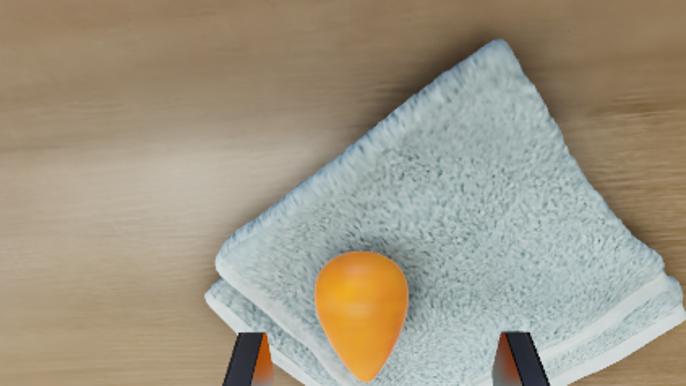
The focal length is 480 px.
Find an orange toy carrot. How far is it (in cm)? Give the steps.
Location: (362, 321)
Edges: (318, 317), (405, 317)
Span in the image = 405 - 318 = 87 px
Actual span: about 3.8 cm
Depth = focal length * actual span / span in the image = 480 * 3.8 / 87 = 21.0 cm
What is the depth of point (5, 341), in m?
0.27
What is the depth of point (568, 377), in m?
0.25
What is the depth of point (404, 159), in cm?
19.7
